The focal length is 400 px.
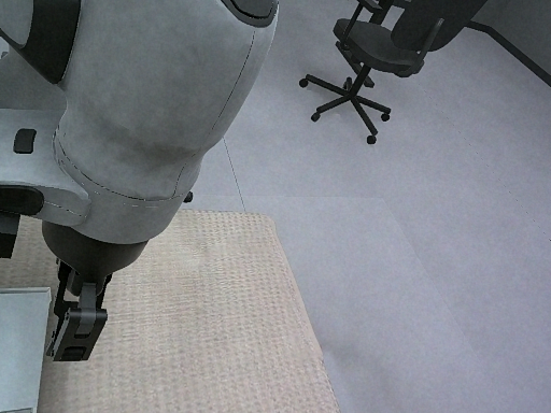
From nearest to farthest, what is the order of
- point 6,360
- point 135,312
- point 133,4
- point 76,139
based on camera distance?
1. point 133,4
2. point 76,139
3. point 6,360
4. point 135,312

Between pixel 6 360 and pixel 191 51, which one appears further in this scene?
pixel 6 360

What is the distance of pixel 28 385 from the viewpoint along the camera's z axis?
38.1 cm

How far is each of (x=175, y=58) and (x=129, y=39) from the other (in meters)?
0.022

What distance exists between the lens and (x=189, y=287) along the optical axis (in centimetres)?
54.8

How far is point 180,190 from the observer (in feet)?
0.810

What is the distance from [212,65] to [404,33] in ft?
6.642

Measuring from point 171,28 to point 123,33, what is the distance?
0.93 inches

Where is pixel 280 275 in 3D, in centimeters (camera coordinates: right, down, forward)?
(0.7, 10.6, 61.4)

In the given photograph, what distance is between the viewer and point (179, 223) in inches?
24.21

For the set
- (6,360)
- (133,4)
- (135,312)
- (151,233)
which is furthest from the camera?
(135,312)

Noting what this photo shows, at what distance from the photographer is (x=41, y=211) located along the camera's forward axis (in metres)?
0.234

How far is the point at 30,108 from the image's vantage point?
22.75 inches

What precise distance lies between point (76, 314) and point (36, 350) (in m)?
0.180

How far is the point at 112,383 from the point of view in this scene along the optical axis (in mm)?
438

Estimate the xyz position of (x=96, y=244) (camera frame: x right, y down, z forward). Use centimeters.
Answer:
(-11.8, 2.5, 26.5)

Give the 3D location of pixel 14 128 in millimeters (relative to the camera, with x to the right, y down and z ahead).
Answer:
(-155, -46, 239)

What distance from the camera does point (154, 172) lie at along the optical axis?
0.224m

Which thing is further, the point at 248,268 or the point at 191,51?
the point at 248,268

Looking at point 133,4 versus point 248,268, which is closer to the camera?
point 133,4

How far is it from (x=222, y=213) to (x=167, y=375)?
27.1cm

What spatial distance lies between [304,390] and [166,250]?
26.6 centimetres

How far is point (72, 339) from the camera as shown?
0.939 ft
